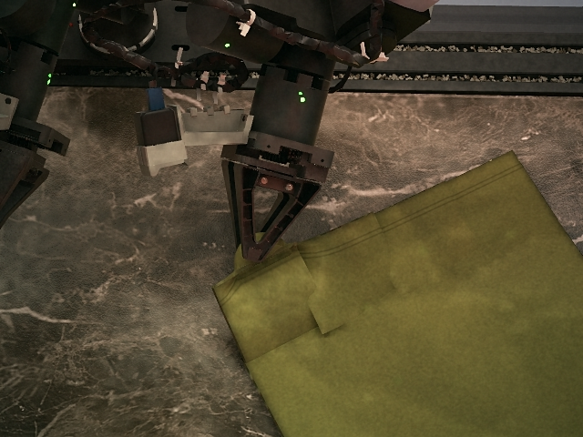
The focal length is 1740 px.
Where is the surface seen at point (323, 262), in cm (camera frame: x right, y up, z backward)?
(2.6, -3.6, -141.6)

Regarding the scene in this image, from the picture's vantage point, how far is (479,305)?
142.2 cm

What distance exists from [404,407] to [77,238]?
30.7cm

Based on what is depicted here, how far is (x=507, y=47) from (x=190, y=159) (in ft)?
0.991

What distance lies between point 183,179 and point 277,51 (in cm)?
18.0

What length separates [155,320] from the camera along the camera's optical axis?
1421mm

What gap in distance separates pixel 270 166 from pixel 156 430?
228 millimetres

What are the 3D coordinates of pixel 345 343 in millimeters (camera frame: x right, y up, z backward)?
(44, -101, -1405)

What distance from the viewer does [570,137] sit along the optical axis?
149.8cm

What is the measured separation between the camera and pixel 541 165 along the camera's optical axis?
1.486 metres

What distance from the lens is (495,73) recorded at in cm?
152.8

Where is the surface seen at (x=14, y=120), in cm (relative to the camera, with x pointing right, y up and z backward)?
(-19.9, 7.0, -124.8)

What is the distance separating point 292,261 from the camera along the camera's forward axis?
4.615 feet

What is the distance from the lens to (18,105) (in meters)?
1.261

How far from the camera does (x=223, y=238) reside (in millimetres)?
1454

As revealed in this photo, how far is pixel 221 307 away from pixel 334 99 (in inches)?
9.29

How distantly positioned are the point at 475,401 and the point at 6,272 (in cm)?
39.9

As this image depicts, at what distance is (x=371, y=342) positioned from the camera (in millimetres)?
1406
